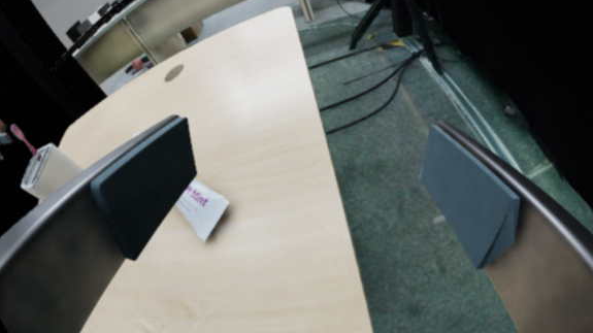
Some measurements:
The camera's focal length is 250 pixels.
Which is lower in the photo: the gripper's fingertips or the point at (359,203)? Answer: the point at (359,203)
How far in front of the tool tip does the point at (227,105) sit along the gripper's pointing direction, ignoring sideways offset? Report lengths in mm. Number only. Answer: 229
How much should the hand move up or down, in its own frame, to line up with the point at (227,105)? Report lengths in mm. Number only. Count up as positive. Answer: -45
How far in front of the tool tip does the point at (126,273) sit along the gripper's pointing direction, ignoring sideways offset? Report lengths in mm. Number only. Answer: 56
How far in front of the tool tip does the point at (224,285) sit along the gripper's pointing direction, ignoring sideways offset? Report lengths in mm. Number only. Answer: 46
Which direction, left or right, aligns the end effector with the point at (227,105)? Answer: left
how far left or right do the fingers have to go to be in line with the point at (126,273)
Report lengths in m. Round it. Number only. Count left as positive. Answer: +0.21
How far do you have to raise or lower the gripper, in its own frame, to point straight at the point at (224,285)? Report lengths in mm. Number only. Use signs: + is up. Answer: -150
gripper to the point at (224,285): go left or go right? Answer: left
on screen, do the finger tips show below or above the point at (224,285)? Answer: above
